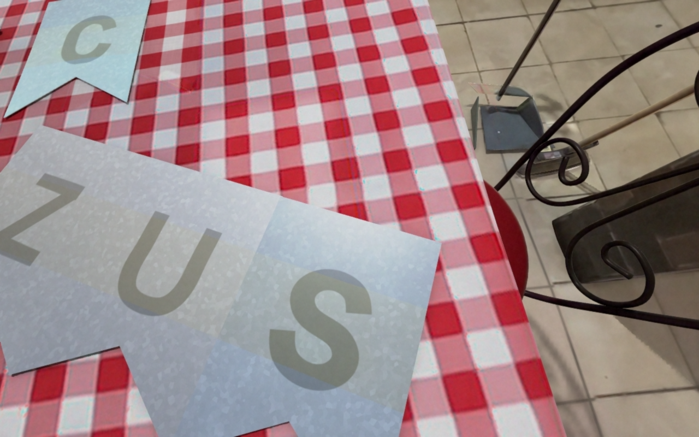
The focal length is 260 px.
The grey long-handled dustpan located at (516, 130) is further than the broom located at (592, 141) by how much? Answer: 24.4cm
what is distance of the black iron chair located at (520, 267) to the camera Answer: 42.5cm
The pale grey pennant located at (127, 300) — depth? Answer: 17.0cm
